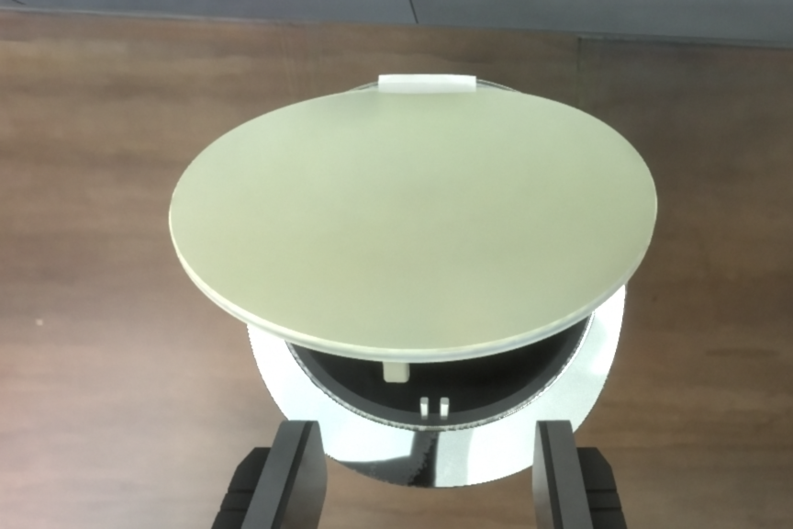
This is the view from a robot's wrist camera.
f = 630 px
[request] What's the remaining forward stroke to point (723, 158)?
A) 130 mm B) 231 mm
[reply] B
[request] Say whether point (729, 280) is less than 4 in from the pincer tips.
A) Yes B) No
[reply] B
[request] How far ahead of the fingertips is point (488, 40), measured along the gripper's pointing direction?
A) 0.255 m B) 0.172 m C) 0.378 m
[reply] A
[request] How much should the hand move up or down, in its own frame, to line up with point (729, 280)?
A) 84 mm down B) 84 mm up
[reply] A
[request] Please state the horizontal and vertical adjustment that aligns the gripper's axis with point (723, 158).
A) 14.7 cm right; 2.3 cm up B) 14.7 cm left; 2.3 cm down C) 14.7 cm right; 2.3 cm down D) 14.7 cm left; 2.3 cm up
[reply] C
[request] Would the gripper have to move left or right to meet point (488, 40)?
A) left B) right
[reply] B
